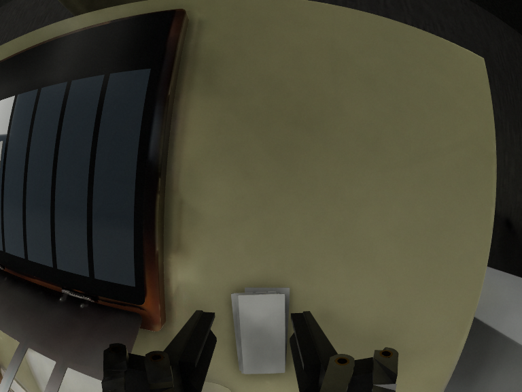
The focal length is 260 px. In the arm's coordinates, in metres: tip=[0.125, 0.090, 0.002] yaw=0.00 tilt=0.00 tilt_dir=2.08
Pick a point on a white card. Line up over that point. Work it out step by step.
White card: at (235, 317)
Going straight down, the gripper lands at: (254, 308)
Offset right in the image ≈ -0.014 m
Offset up in the image ≈ -0.011 m
Image right, in the arm's axes = (cos(yaw), sin(yaw)) = (cos(0.00), sin(0.00)) = (1.000, 0.000)
Image up, in the arm's axes = (-sin(yaw), cos(yaw)) = (0.000, 1.000)
Move = offset right · image right + offset up · image up = -0.014 · (1.000, 0.000) + (-0.011) · (0.000, 1.000) = (-0.014, -0.011) m
New position = tip + move = (0.125, 0.090) + (-0.014, -0.011) = (0.111, 0.079) m
Length of the move = √((-0.014)² + (-0.011)²) = 0.018 m
Lined up to begin with (within 0.02 m)? 0.018 < 0.02, so yes
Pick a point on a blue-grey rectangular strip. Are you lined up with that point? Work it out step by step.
Blue-grey rectangular strip: at (50, 95)
Going straight down, the gripper lands at: (254, 308)
Offset right in the image ≈ -0.196 m
Offset up in the image ≈ 0.178 m
Image right, in the arm's axes = (cos(yaw), sin(yaw)) = (cos(0.00), sin(0.00)) = (1.000, 0.000)
Image up, in the arm's axes = (-sin(yaw), cos(yaw)) = (0.000, 1.000)
Move = offset right · image right + offset up · image up = -0.196 · (1.000, 0.000) + 0.178 · (0.000, 1.000) = (-0.196, 0.178) m
New position = tip + move = (0.125, 0.090) + (-0.196, 0.178) = (-0.071, 0.268) m
Length of the move = √((-0.196)² + 0.178²) = 0.265 m
Lined up (within 0.02 m)? 0.265 ≥ 0.02, so no
